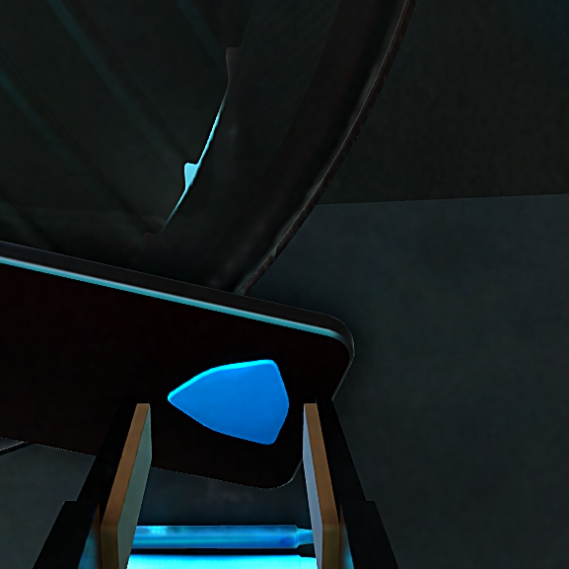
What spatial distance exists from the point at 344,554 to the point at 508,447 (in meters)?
0.099

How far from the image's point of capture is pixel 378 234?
0.166 meters

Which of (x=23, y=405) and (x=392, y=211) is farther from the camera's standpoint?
(x=23, y=405)

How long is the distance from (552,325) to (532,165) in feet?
0.157

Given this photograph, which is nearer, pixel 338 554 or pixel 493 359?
pixel 338 554

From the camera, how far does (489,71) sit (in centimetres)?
14.0

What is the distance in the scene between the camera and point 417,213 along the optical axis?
162mm

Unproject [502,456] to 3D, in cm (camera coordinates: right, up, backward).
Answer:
(6.1, -4.8, -21.8)

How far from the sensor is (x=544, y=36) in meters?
0.136

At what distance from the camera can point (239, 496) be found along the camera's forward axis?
233 millimetres

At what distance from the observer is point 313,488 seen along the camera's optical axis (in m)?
0.157

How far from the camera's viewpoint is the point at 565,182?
0.157 m

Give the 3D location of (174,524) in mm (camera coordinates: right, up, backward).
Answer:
(-36, -76, -243)

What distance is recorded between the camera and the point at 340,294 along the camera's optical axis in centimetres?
17.8

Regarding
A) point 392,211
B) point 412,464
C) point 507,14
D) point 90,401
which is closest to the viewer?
point 507,14

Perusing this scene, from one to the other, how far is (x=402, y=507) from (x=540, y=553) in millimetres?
52
